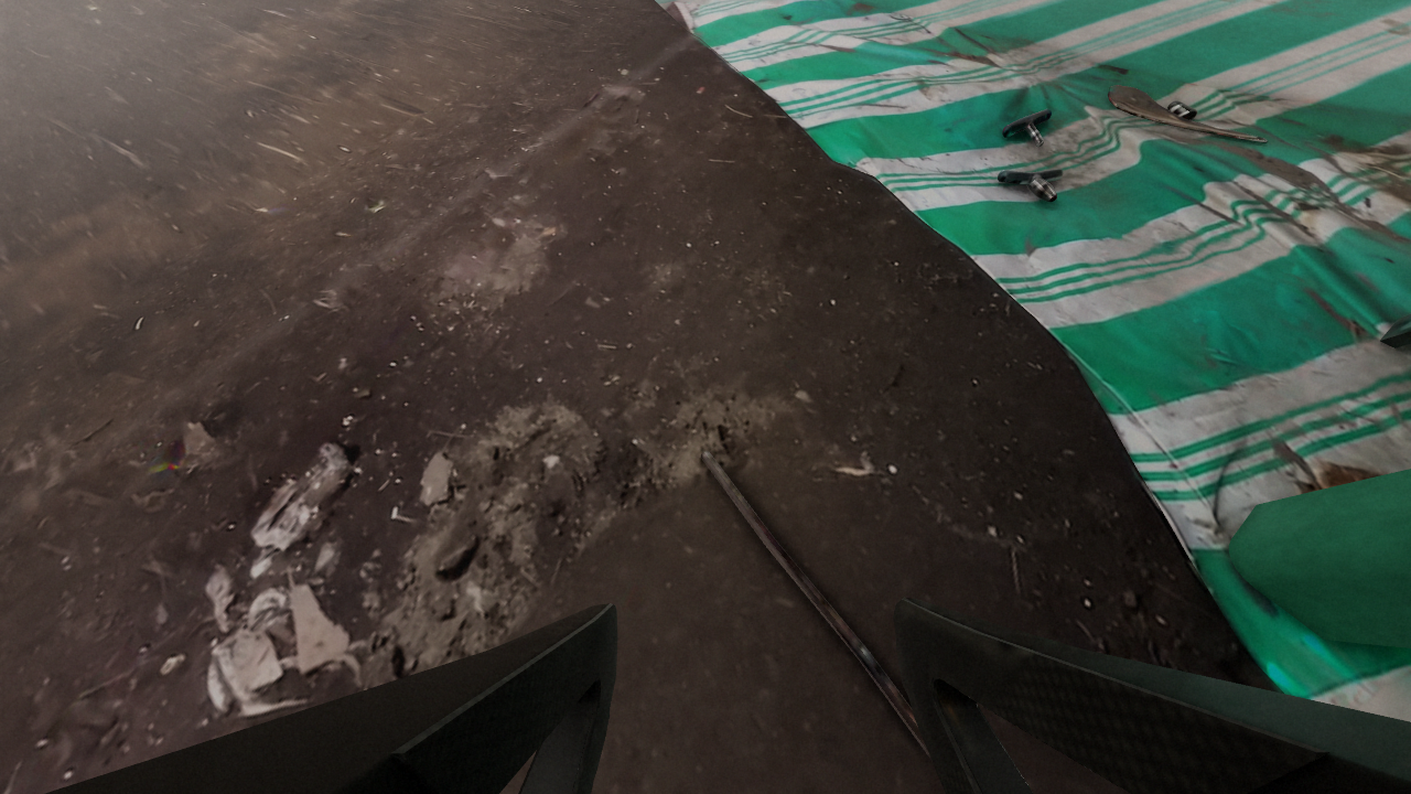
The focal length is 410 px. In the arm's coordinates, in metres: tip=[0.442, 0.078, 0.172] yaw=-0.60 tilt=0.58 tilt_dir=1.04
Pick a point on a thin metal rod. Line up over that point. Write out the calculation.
Thin metal rod: pixel (898, 700)
Where the gripper would land: (737, 623)
Offset right in the image ~ 0.086 m
Offset up in the image ~ -0.037 m
Image right, in the arm's axes = (cos(yaw), sin(yaw)) = (cos(-0.60), sin(-0.60)) = (0.825, -0.565)
Image up, in the arm's axes = (-sin(yaw), cos(yaw)) = (0.565, 0.825)
Move = offset right * image right + offset up * image up = 0.086 * (0.825, -0.565) + (-0.037) * (0.565, 0.825) = (0.050, -0.079) m
Target = tip + move = (0.442, 0.078) + (0.050, -0.079) = (0.492, -0.001) m
Length of the move = sqrt(0.050**2 + (-0.079)**2) = 0.093 m
Lined up before moving (within 0.02 m)? 0.093 >= 0.02, so no
